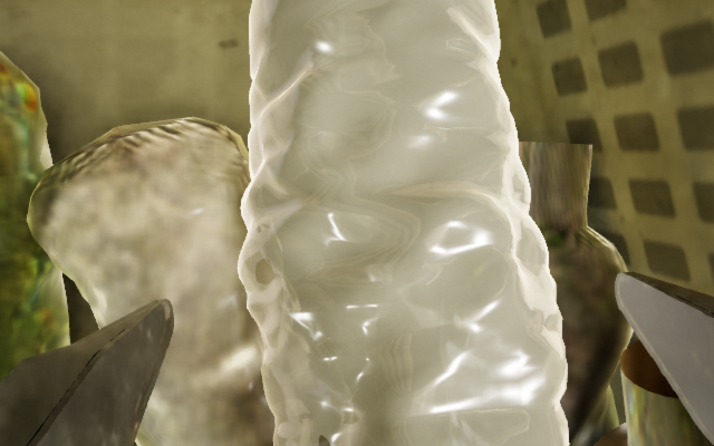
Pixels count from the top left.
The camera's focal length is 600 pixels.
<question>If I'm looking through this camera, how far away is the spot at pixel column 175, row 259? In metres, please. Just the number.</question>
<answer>0.156</answer>
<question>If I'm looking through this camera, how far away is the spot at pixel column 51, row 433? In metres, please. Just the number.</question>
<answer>0.077</answer>
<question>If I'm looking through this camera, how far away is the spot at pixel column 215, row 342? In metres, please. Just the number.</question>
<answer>0.161</answer>
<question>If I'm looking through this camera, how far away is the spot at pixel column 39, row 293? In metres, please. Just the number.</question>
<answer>0.178</answer>
